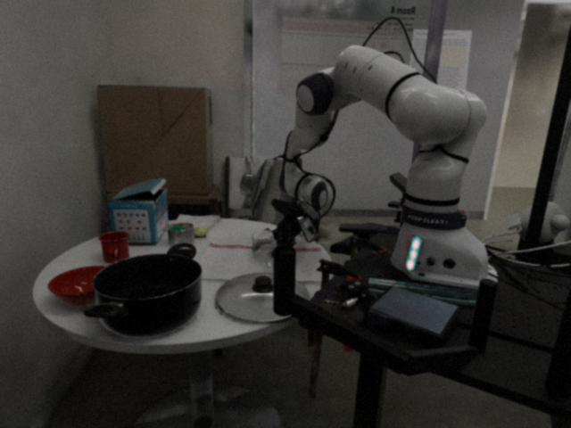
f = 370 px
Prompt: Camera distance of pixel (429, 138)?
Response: That's 699 mm.

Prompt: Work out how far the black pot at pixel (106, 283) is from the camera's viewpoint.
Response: Around 912 mm.

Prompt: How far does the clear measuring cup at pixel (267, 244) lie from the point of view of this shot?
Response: Looks like 1173 mm.

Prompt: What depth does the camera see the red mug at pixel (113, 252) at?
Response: Estimated at 1165 mm.

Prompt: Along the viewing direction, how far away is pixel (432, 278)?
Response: That's 769 mm.

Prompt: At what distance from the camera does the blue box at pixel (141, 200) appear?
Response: About 1299 mm.

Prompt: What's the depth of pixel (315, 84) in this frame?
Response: The camera is 911 mm from pixel (315, 84).

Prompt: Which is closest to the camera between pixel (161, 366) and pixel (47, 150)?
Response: Pixel (47, 150), it seems.

